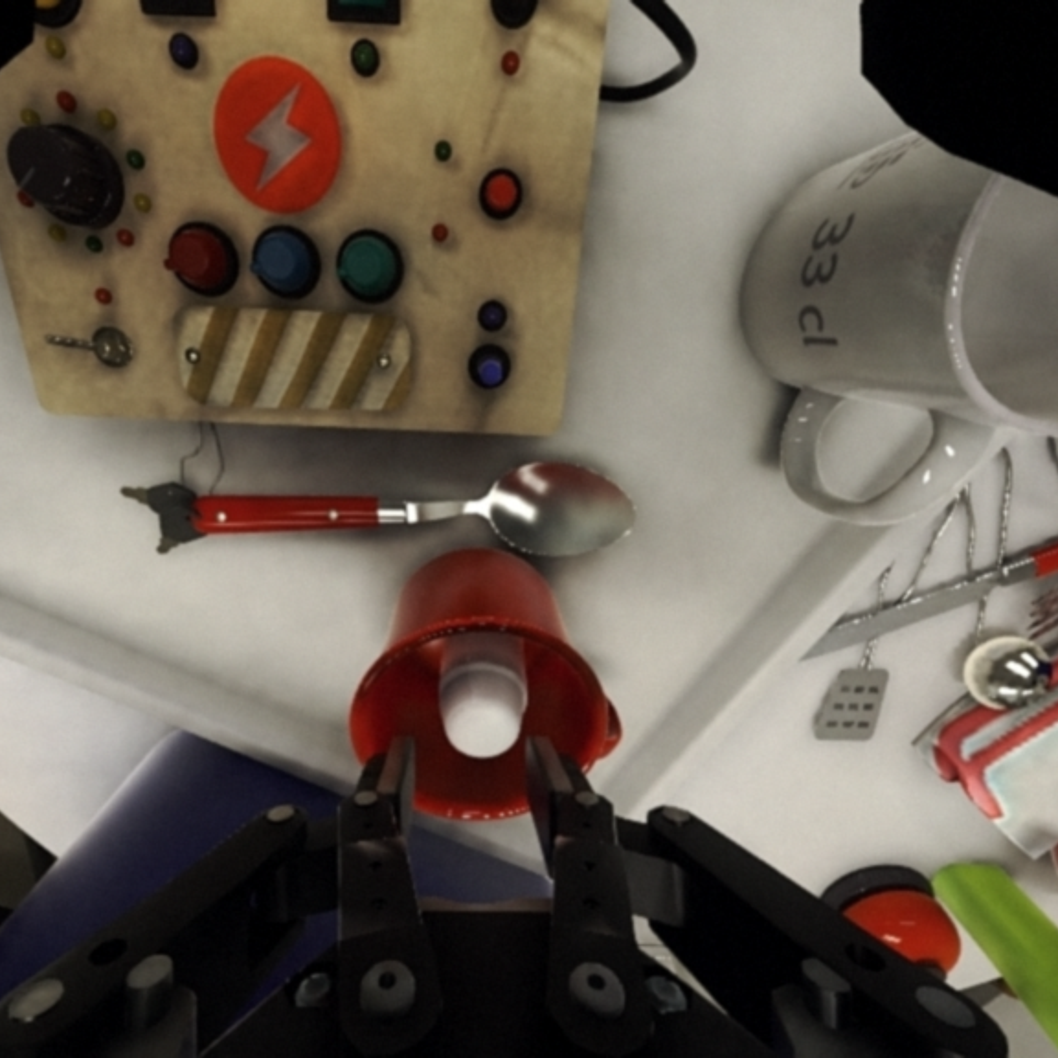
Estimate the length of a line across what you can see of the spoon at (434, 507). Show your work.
Real size ≈ 18.8 cm
Edges: (194, 507), (633, 507)
Apparent size = 633 - 194 = 439 px
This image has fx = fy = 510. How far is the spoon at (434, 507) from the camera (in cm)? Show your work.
Depth = focal length × real size / apparent size = 510 × 18.8 / 439 = 21.8 cm
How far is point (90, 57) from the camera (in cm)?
15.1
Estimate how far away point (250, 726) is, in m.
0.26
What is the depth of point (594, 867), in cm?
9.1
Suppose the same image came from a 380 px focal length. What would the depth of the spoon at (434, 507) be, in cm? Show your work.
Depth = focal length × real size / apparent size = 380 × 18.8 / 439 = 16.3 cm
